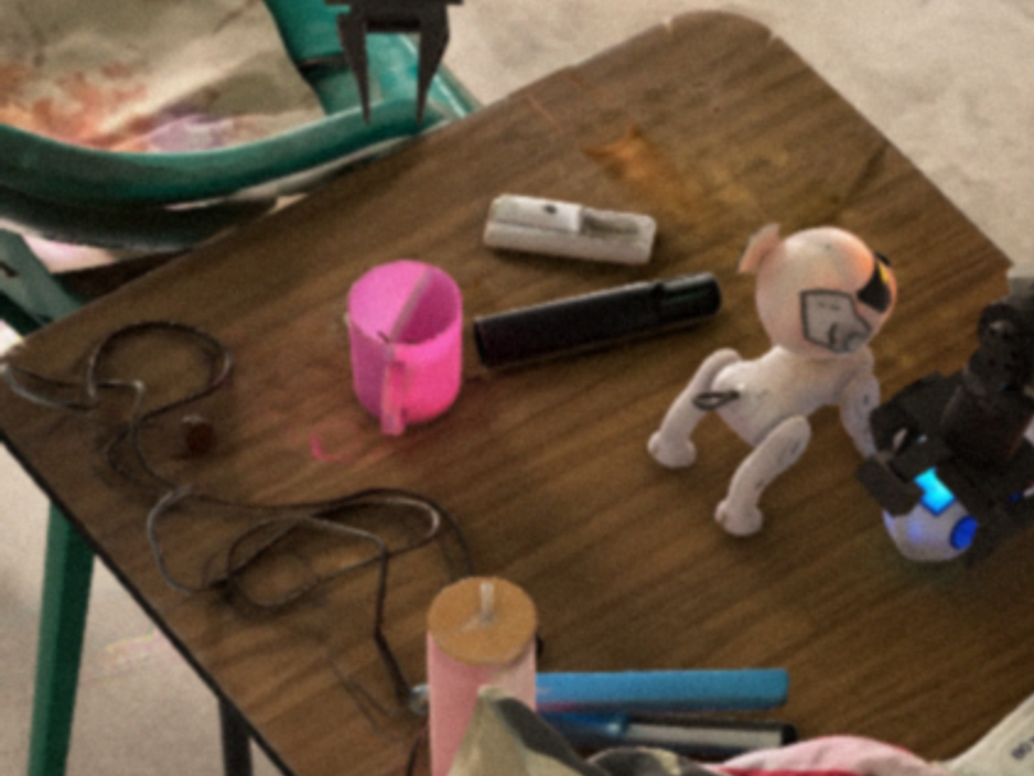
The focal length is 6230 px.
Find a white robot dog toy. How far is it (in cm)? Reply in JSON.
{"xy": [801, 300], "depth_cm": 439.7}
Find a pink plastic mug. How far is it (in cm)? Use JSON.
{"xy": [431, 367], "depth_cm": 453.3}
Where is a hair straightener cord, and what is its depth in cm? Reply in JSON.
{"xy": [241, 595], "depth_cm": 446.0}
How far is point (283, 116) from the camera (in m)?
5.028
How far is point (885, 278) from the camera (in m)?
4.462
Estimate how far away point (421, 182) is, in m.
4.740
